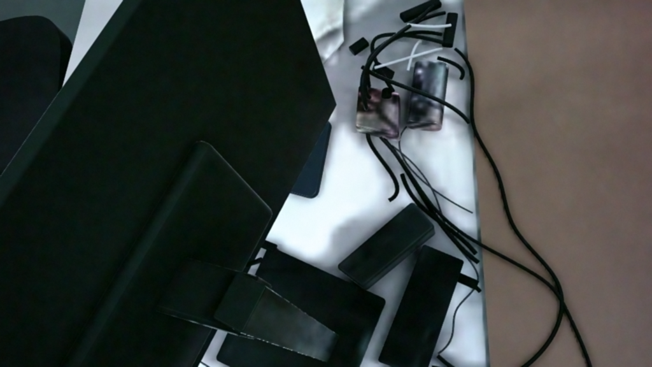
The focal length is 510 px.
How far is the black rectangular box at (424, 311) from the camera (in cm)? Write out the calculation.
Real size ≈ 5.6 cm
Edge pixels: (400, 302), (444, 319)
Size in pixels = √((444 − 400)² + (319 − 302)²) = 47 px
Depth = focal length × real size ÷ size in pixels = 510 × 5.6 ÷ 47 = 60.8 cm
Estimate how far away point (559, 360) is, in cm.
59.2
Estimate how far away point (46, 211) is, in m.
0.282
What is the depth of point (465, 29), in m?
0.785
